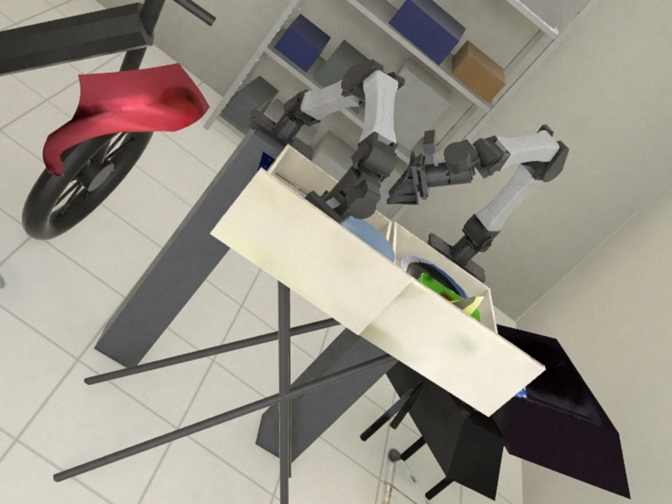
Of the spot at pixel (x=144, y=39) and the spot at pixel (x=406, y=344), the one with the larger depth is the spot at pixel (x=144, y=39).
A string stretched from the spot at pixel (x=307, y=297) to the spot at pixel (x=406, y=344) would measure 0.8 feet.
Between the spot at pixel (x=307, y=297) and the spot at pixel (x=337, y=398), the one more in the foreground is the spot at pixel (x=307, y=297).
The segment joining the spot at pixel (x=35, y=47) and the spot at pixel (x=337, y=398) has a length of 4.4 feet.
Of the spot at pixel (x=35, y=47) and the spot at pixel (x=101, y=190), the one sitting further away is the spot at pixel (x=101, y=190).
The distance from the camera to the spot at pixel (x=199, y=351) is 7.6 feet.
